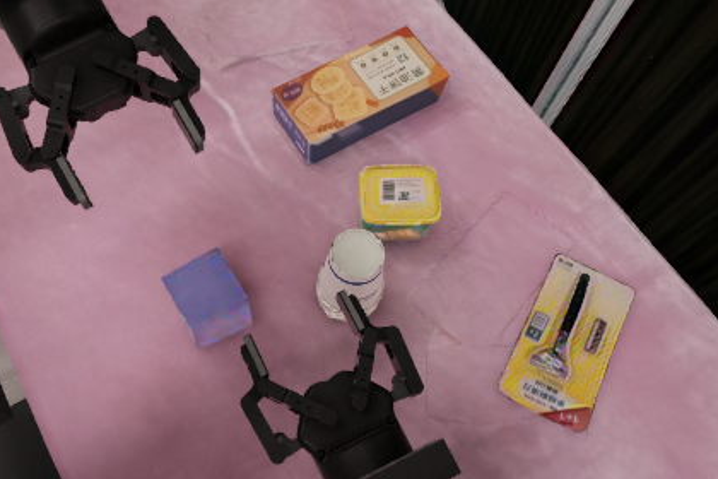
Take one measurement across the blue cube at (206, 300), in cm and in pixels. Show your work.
True size: about 6.8 cm
Endpoints: (180, 314), (239, 283)
Size in the image = sqrt((239 - 180)^2 + (314 - 283)^2) = 67 px
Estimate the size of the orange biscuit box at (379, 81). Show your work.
True size: about 20.5 cm
Endpoints: (285, 129), (432, 56)
Size in the image = sqrt((432 - 285)^2 + (129 - 56)^2) = 164 px
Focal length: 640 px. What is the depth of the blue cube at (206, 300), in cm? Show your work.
Depth = focal length * true size / size in the image = 640 * 6.8 / 67 = 65.0 cm
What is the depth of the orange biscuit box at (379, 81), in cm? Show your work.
Depth = focal length * true size / size in the image = 640 * 20.5 / 164 = 80.0 cm
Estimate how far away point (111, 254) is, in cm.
75.7
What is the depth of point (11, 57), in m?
0.873
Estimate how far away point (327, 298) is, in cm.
69.6
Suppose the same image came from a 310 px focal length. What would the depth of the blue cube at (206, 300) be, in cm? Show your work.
Depth = focal length * true size / size in the image = 310 * 6.8 / 67 = 31.5 cm
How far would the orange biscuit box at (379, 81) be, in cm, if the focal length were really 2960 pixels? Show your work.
Depth = focal length * true size / size in the image = 2960 * 20.5 / 164 = 370.0 cm
